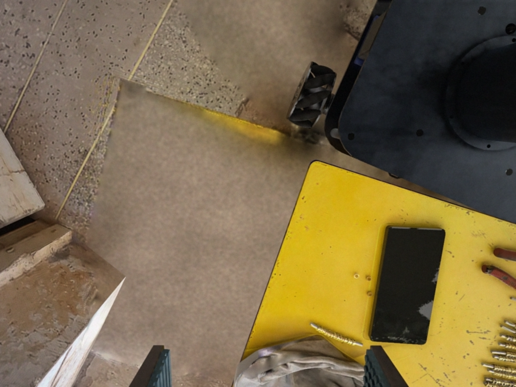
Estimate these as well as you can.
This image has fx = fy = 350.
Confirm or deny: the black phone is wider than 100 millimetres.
no
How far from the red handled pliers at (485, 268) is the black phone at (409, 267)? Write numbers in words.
eighty-nine millimetres
